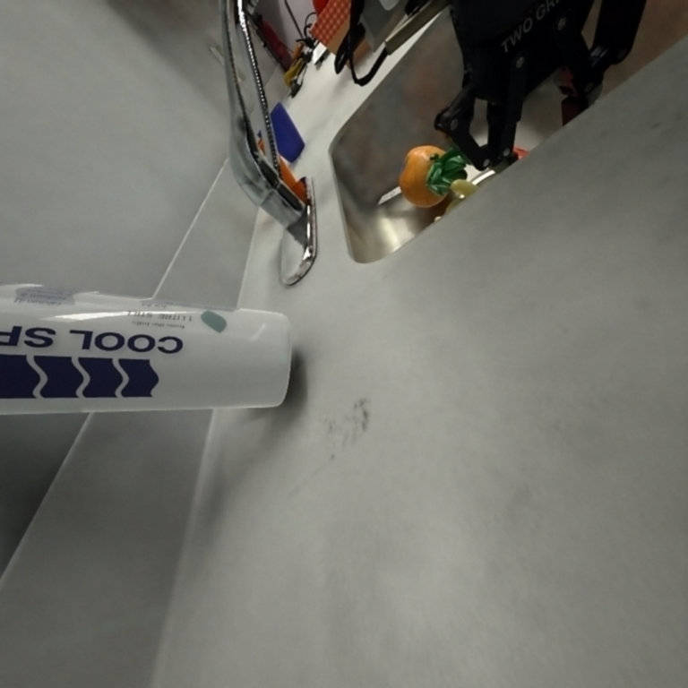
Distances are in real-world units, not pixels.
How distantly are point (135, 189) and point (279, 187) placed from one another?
231 millimetres

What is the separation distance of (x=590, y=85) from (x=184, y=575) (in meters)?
0.501

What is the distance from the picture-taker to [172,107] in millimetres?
528

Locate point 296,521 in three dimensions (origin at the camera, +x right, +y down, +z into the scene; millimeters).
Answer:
(-28, 105, 144)

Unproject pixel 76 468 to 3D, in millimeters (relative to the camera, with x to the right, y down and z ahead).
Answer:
(-197, 92, 179)

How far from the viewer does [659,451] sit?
71 mm

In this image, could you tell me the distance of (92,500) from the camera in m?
0.178

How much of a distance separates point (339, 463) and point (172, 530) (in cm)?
17.7

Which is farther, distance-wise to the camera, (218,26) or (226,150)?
(218,26)

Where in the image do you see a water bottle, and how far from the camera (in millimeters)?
(116, 341), 130 millimeters

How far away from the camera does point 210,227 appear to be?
0.415m

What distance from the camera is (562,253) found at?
0.109 m

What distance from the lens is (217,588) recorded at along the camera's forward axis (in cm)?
16.3

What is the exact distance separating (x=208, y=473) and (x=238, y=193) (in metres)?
0.557

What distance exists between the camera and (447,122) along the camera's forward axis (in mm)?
197

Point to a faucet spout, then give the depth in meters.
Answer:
(245, 41), 0.302 meters

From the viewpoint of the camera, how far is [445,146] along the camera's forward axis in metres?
0.451

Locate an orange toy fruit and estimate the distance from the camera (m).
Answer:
(426, 190), 0.359 m

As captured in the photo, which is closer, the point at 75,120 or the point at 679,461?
the point at 679,461

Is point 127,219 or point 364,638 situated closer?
point 364,638
